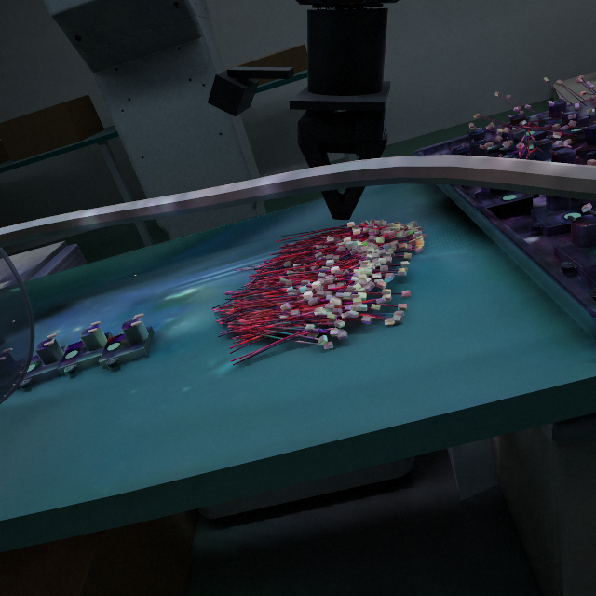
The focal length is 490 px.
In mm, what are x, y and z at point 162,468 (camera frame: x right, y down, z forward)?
(-72, 91, 259)

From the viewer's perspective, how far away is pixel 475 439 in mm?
246

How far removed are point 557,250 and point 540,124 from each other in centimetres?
29.4

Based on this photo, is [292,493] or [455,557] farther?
[292,493]

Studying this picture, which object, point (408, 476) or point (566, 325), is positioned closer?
point (566, 325)

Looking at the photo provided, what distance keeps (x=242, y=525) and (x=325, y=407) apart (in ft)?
3.13

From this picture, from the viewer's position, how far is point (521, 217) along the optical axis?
1.234ft

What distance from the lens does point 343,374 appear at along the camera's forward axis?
0.28m

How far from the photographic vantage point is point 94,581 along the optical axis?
0.73 meters

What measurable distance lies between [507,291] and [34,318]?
1.477 ft

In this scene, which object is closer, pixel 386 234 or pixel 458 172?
pixel 458 172

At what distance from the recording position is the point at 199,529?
44.11 inches

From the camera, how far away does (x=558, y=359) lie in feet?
0.81

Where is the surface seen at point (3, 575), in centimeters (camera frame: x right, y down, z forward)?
(-46.2, 43.5, 76.8)

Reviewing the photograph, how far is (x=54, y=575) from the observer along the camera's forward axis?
2.430 ft

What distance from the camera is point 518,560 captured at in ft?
2.85

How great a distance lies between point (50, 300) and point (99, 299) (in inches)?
3.13
